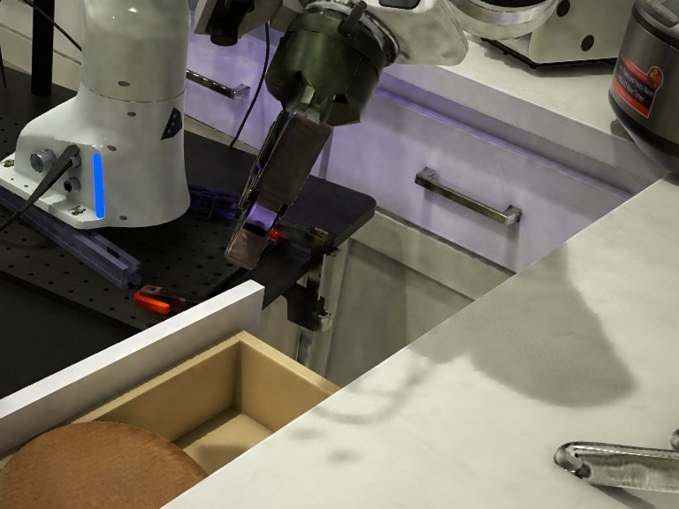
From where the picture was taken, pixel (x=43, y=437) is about 788 mm away.
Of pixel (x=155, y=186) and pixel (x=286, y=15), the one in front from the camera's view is pixel (x=286, y=15).
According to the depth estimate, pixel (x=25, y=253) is 1158 mm from the camera.
